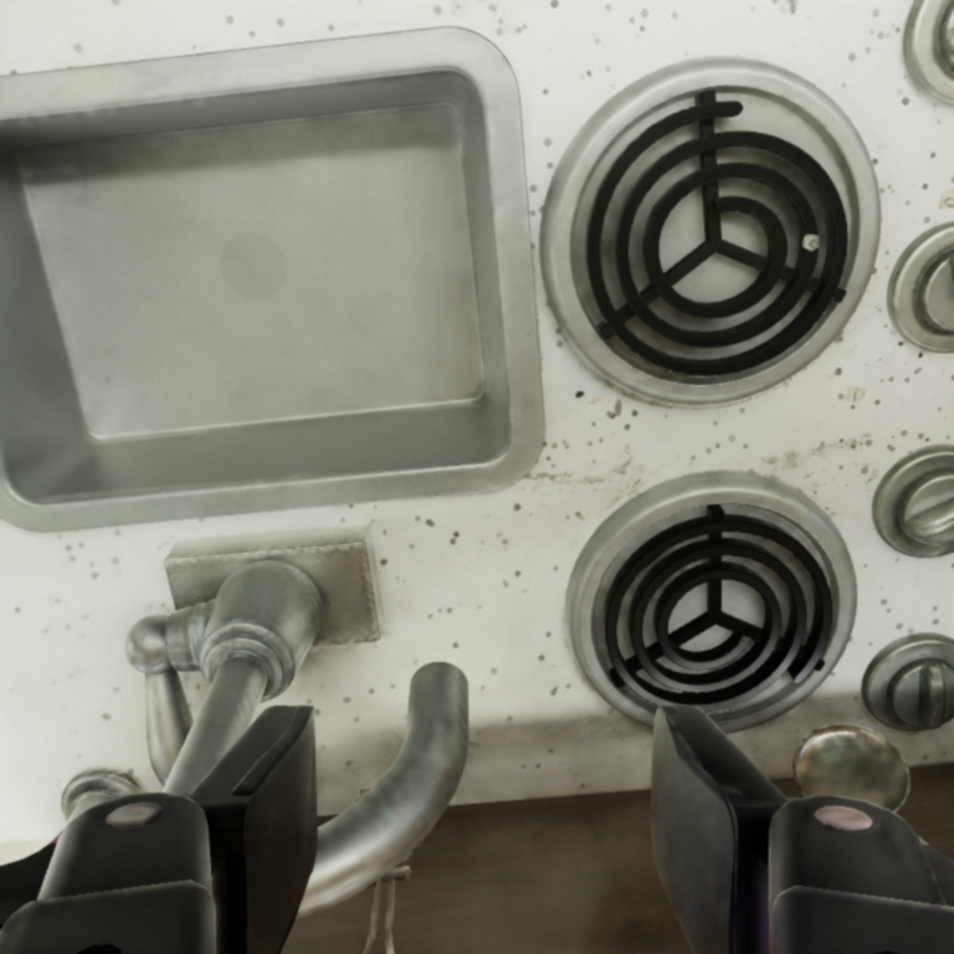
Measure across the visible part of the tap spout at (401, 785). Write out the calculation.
Actual span ≈ 7.9 cm
Edge pixels: (325, 909), (467, 680)
Span in the image = sqrt((467 - 325)^2 + (909 - 680)^2) = 269 px
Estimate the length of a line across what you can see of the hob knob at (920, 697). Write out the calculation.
Actual span ≈ 3.4 cm
Edge pixels: (920, 658), (920, 726)
Span in the image = 726 - 658 = 68 px
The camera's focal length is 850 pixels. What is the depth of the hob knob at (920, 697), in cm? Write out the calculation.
Distance = focal length * actual span / span in the image = 850 * 3.4 / 68 = 42.5 cm
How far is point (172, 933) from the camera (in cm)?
4.7
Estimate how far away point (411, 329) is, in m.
0.425
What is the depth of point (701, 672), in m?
0.409
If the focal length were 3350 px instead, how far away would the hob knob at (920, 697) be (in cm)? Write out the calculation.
Distance = focal length * actual span / span in the image = 3350 * 3.4 / 68 = 167.5 cm
